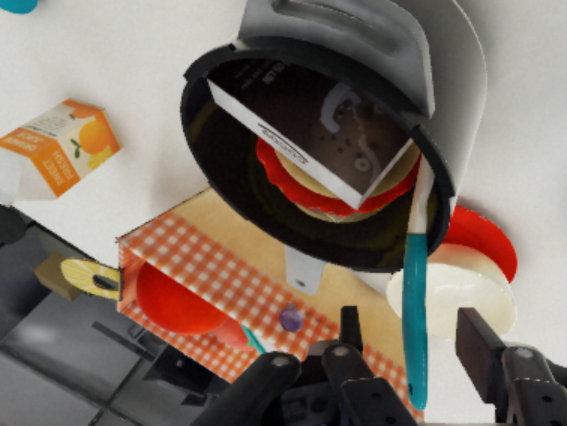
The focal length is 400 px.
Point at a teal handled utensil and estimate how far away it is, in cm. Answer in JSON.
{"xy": [416, 377], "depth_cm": 15.8}
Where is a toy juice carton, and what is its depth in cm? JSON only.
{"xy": [21, 161], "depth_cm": 27.9}
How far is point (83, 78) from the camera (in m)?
0.307
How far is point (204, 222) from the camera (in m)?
0.293
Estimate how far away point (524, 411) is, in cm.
9.0
